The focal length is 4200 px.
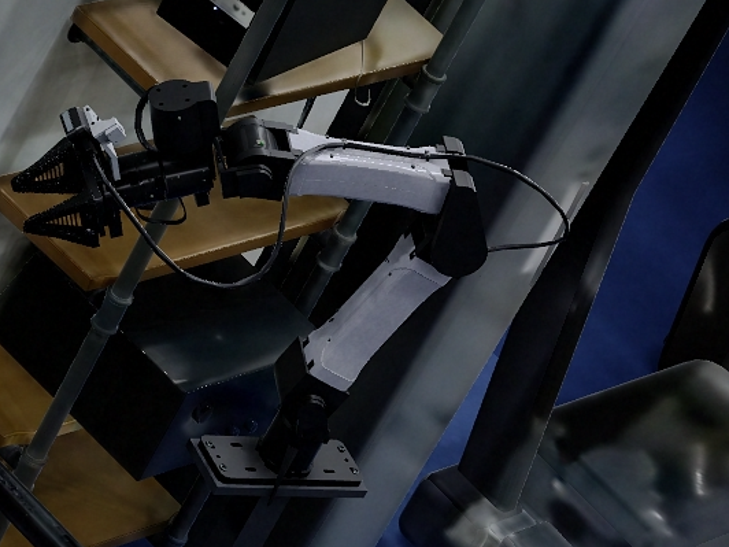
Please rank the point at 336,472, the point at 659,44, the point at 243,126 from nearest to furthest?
the point at 243,126 < the point at 336,472 < the point at 659,44

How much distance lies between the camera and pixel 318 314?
6.108 meters

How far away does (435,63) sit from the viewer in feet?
17.370

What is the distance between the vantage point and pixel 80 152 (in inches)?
177.73

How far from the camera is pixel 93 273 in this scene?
511.2 centimetres

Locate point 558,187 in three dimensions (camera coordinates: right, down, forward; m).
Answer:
(0.272, -0.121, 5.903)

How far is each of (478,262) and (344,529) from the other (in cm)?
167.6

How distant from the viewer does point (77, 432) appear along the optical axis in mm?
5787

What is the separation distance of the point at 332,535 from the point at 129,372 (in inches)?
40.08

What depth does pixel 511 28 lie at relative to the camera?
5814mm

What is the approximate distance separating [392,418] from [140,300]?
83.4 centimetres

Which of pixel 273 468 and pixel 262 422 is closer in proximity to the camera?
pixel 273 468

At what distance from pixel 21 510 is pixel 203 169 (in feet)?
1.415

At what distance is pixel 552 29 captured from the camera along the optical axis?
5778 millimetres

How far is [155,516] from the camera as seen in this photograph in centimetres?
571.7

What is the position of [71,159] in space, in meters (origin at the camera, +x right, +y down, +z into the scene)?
(-0.314, -0.122, 4.513)

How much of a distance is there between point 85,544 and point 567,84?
0.920m

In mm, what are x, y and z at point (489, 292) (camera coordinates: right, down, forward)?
(179, 27, 5993)

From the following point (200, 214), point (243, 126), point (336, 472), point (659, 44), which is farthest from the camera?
point (659, 44)

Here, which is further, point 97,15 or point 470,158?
point 97,15

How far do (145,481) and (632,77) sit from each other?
874 mm

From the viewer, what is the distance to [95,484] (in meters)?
5.711

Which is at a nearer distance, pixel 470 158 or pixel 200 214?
pixel 470 158
